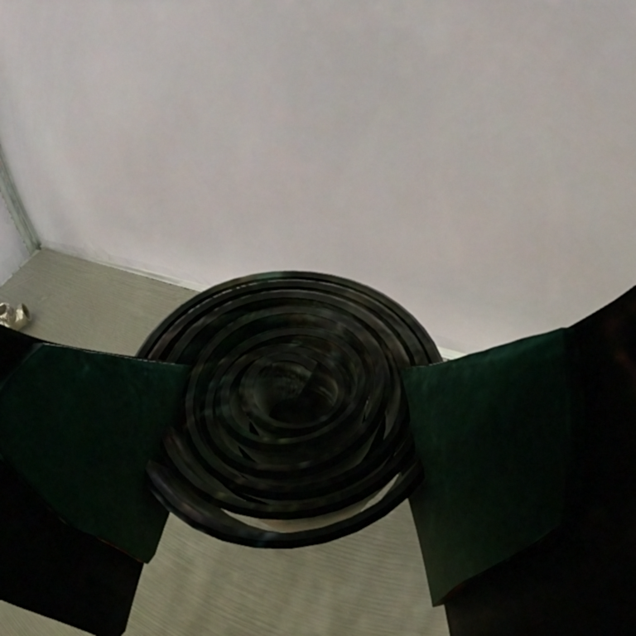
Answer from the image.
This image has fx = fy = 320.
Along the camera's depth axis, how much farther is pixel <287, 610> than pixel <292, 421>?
0.028 metres
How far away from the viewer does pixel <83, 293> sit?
0.311 metres
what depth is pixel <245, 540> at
0.046 metres
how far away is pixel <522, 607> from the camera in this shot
0.022 metres
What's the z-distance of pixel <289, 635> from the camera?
0.111 metres
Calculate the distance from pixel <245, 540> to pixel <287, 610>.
0.144 metres
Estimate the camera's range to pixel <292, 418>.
0.095 metres
